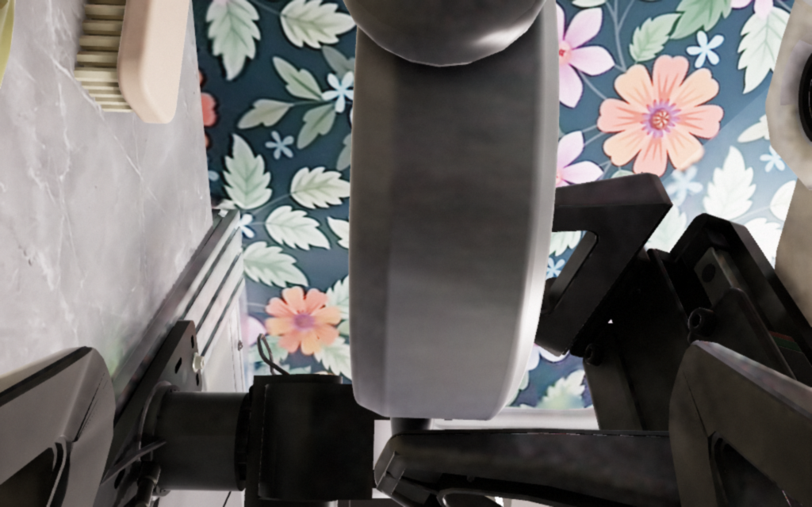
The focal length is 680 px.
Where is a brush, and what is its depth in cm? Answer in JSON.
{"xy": [151, 69], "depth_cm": 36.6}
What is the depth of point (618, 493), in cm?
12.3
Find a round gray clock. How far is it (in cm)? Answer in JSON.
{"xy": [478, 253], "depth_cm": 9.7}
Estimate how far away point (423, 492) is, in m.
0.14
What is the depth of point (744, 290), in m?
0.19
